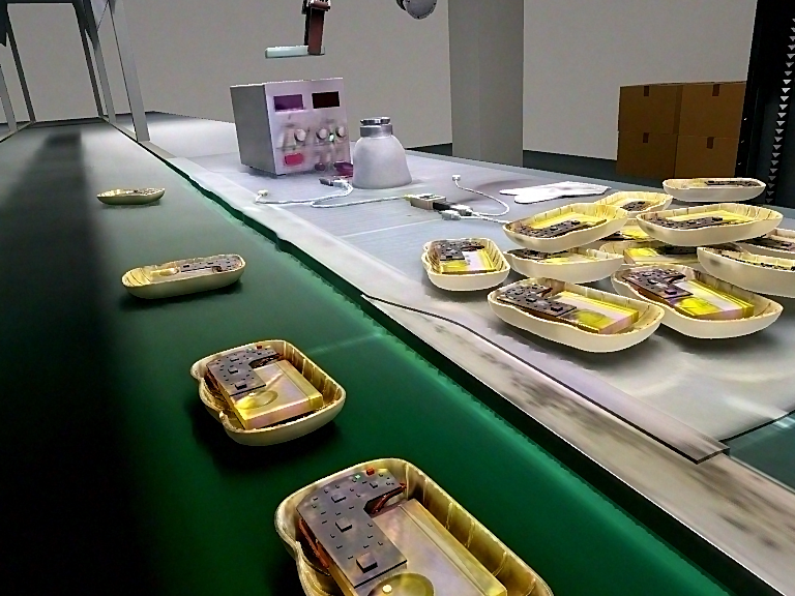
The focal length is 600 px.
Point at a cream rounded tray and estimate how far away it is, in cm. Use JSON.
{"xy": [694, 229], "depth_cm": 41.8}
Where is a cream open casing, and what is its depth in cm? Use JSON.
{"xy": [269, 394], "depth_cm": 29.7}
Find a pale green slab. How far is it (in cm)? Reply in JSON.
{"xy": [287, 52], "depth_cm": 97.1}
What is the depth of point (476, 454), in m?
0.267
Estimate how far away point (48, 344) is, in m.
0.421
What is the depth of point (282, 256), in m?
0.598
